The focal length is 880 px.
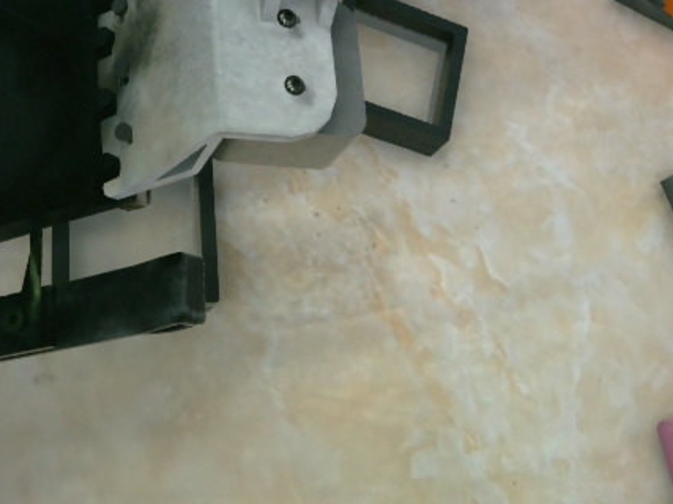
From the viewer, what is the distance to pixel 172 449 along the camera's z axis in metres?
0.38

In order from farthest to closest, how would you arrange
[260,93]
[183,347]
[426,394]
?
[426,394] > [183,347] > [260,93]

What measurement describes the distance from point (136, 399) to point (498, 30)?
0.29 meters

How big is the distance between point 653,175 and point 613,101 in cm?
4.9

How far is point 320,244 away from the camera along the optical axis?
1.401 ft

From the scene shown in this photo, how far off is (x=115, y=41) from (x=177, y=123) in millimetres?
49

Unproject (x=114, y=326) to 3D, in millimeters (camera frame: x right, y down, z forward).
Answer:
(-67, 23, 265)

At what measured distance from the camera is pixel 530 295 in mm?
456

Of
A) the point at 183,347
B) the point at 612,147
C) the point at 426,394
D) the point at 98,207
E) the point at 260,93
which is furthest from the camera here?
the point at 612,147

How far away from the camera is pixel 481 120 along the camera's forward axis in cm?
47.8

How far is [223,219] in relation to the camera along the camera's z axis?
1.361 feet

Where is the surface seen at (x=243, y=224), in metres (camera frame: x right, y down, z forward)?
(-0.044, -0.013, 0.417)

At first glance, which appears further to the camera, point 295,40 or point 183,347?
point 183,347

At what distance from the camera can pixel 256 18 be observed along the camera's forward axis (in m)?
0.23

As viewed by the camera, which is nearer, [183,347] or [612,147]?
[183,347]

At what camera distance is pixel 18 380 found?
14.42 inches

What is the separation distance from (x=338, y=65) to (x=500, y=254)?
23.8cm

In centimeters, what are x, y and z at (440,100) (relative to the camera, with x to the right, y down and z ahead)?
(5.4, -7.8, 45.2)

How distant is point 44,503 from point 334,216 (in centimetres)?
18.5

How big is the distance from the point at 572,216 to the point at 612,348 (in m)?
0.07

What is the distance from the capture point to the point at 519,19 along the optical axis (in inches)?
19.91

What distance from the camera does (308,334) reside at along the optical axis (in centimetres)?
41.2

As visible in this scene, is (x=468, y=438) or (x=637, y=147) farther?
(x=637, y=147)
